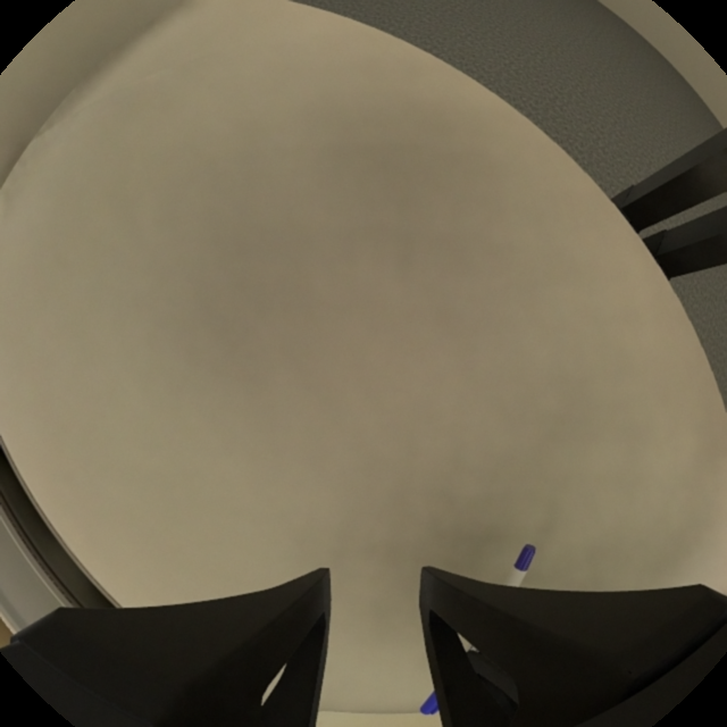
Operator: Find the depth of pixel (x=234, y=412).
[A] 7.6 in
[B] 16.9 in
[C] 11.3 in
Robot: [A]
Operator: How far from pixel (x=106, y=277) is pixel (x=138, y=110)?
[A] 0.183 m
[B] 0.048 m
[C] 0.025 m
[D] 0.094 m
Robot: [A]
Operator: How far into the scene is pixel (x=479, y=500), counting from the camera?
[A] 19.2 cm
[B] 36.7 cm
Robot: [A]
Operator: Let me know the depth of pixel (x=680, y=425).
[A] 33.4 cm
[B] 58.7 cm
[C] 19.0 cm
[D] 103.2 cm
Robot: [C]
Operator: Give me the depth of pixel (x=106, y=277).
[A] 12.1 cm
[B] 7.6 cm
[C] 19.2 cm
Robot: [C]
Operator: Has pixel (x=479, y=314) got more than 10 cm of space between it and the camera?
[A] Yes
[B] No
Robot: [A]
